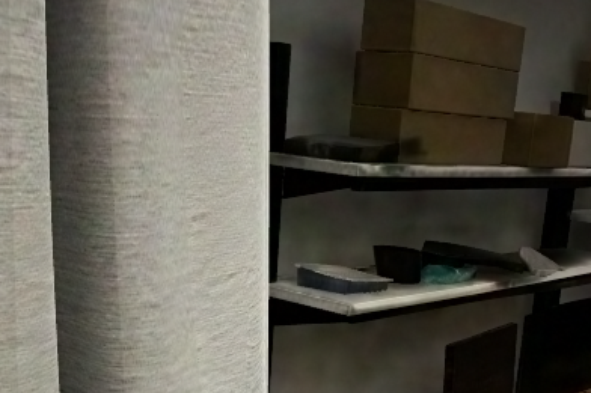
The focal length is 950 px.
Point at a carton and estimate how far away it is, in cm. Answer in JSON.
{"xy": [406, 122], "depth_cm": 232.8}
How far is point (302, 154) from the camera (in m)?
2.283
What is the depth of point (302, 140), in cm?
228.6
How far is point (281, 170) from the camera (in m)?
2.358
